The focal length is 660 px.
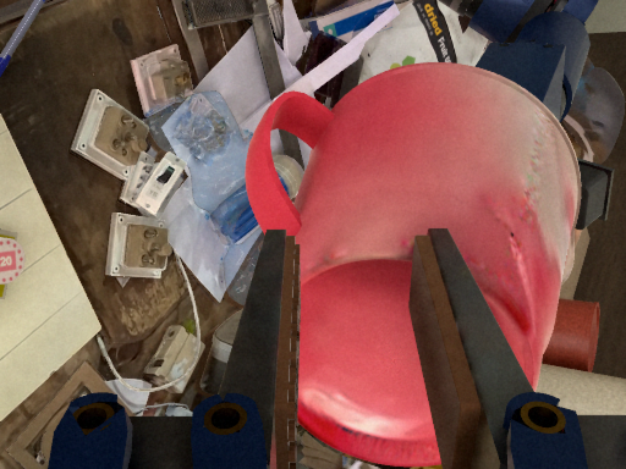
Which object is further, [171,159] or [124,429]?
[171,159]

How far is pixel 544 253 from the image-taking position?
0.171 metres

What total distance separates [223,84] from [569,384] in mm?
570

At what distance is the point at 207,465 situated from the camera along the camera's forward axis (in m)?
0.084

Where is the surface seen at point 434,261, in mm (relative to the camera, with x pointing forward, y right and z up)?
(136, 25, -6)

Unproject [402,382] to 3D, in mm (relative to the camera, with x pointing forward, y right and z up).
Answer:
(185, 25, -42)

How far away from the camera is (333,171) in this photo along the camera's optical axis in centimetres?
18.4

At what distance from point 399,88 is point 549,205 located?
55mm

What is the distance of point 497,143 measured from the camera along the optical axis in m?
0.179

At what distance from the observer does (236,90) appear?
2.719ft

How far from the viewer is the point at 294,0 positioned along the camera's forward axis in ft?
3.006

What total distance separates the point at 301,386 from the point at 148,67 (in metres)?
0.574

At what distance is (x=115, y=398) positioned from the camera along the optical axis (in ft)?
0.309

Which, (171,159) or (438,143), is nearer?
(438,143)

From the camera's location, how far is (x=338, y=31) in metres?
0.934

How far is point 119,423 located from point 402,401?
114 millimetres

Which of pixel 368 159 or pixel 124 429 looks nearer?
pixel 124 429
